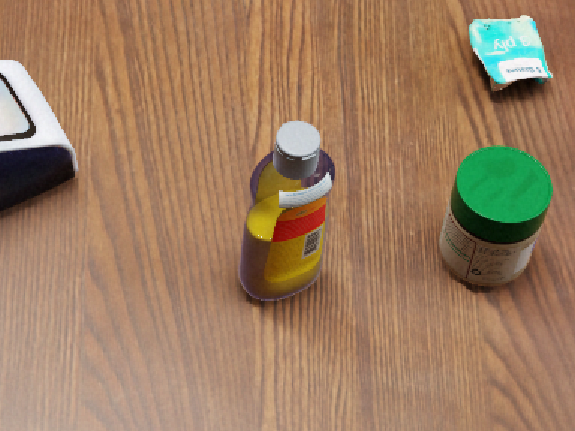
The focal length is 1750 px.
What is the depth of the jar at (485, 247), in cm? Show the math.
True span ≈ 6.6 cm
Endpoints: (440, 233), (528, 262)
Span in the image = √((528 − 440)² + (262 − 233)²) = 93 px
Distance = focal length × true span / span in the image = 1750 × 6.6 / 93 = 124.2 cm
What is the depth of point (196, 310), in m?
1.24
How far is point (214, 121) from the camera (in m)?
1.34
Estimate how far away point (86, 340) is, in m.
1.23
